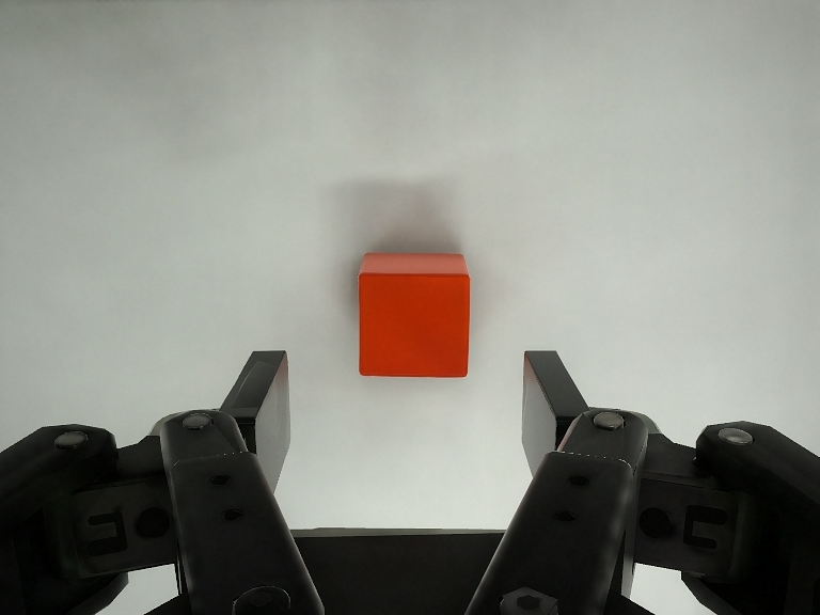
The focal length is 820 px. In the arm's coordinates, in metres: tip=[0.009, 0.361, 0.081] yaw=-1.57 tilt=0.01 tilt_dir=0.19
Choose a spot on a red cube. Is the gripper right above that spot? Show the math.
Red cube: at (426, 302)
Where the gripper would land: (406, 333)
Offset right in the image ~ 0.005 m
Offset up in the image ~ 0.008 m
Image right, in the arm's axes = (cos(yaw), sin(yaw)) = (cos(-1.57), sin(-1.57)) = (0.001, -1.000)
Image up, in the arm's axes = (-sin(yaw), cos(yaw)) = (1.000, 0.001)
Move = offset right * image right + offset up * image up = 0.005 * (0.001, -1.000) + 0.008 * (1.000, 0.001) = (0.008, -0.005) m
Goal = tip + move = (0.009, 0.361) + (0.008, -0.005) = (0.017, 0.356) m
Distance to move = sqrt(0.008**2 + (-0.005)**2) = 0.009 m
Lined up (within 0.02 m)? 0.009 < 0.02, so yes
